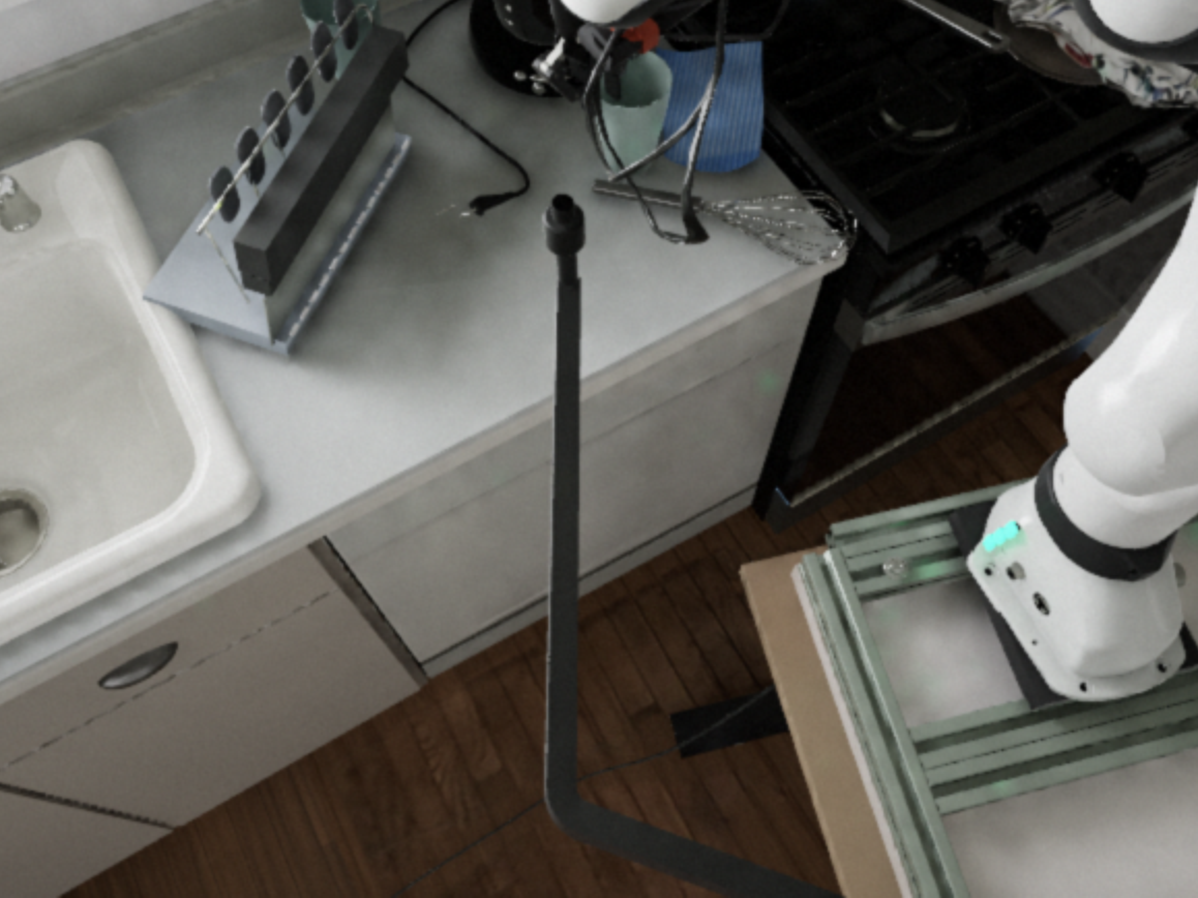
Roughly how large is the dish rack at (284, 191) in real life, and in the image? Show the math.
Actual span ≈ 37.4 cm
Edges: (211, 328), (391, 29)
Apparent span = √((391 − 211)² + (328 − 29)²) = 349 px
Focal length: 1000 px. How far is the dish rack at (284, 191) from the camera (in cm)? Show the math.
Depth = focal length × actual span / apparent span = 1000 × 37.4 / 349 = 107.2 cm
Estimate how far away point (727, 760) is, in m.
1.728
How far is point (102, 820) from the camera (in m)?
1.371
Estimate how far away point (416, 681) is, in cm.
166.2
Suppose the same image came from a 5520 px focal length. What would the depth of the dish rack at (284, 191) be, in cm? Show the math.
Depth = focal length × actual span / apparent span = 5520 × 37.4 / 349 = 591.5 cm
